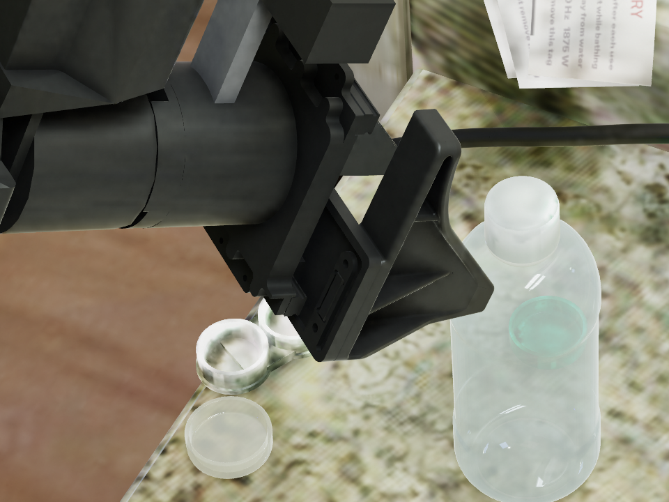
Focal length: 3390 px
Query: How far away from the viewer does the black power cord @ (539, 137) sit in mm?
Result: About 1446 millimetres
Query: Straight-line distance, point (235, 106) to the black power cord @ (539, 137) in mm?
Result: About 317 millimetres
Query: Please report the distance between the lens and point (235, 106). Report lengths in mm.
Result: About 1152 millimetres
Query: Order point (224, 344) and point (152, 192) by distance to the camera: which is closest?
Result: Point (152, 192)
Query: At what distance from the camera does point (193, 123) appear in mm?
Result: About 1140 millimetres
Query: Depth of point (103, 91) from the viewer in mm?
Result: About 1094 millimetres
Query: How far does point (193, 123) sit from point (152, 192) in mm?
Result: About 27 millimetres
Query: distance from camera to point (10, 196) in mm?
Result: About 1090 millimetres
